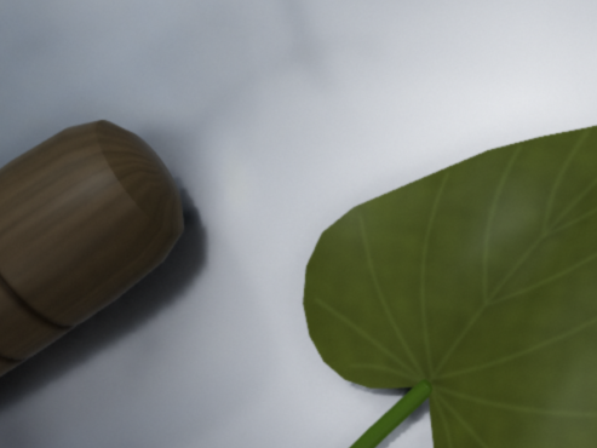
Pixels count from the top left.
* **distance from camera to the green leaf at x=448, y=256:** 180 millimeters.
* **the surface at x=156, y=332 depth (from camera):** 200 millimeters.
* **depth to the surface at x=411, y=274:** 182 millimeters.
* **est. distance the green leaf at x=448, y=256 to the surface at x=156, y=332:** 53 millimeters.
